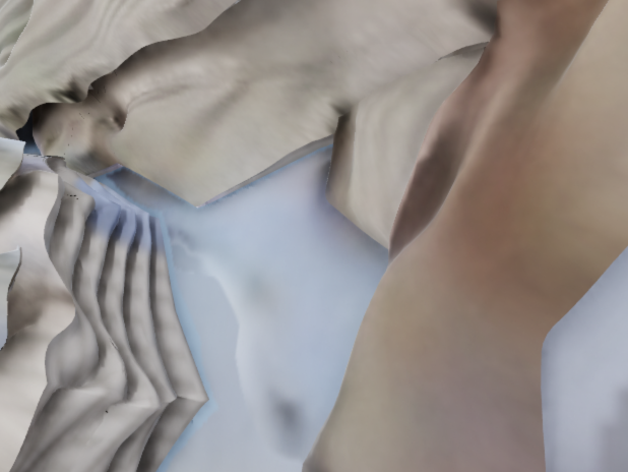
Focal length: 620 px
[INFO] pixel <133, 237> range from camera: 26.7 cm.
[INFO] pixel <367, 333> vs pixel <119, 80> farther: Pixel <119, 80>.
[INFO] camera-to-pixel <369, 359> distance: 17.0 cm.
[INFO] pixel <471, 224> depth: 15.6 cm.
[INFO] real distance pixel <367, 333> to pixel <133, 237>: 13.5 cm.
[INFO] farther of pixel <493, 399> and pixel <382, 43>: Pixel <382, 43>.
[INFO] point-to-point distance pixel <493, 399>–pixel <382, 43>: 11.8 cm.
